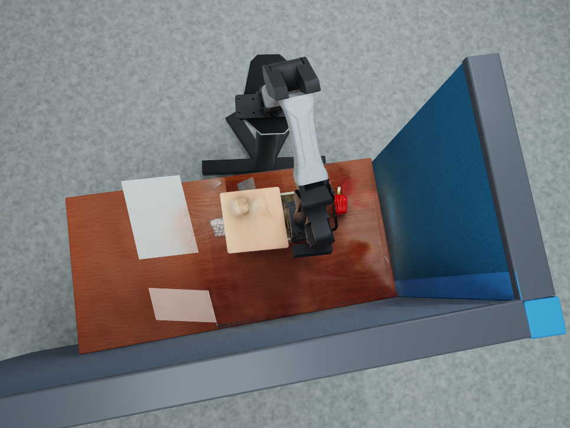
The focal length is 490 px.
Of the two, the light wooden box located at <256, 232> and pixel <281, 421>, the farther is pixel <281, 421>.
Of pixel <488, 416> and pixel <475, 103>, the one nearer the lens is pixel <475, 103>.
Out of pixel <204, 37> and pixel <259, 148>, the one further from the camera is pixel <204, 37>.
As far as I can tell, pixel <287, 46> is 2.29 m from the camera.
The camera is separated from pixel <191, 302> by 1.32 m.
